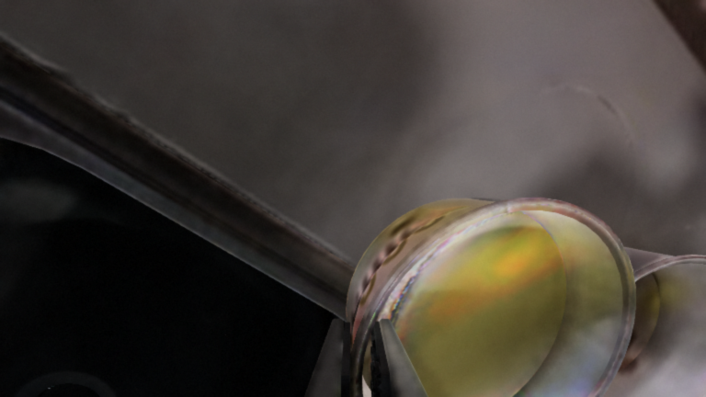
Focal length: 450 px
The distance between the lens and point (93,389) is 351 mm.
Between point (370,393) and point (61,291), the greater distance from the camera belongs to point (61,291).
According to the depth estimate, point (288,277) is 229 mm from the camera.
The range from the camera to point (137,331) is 343 mm.
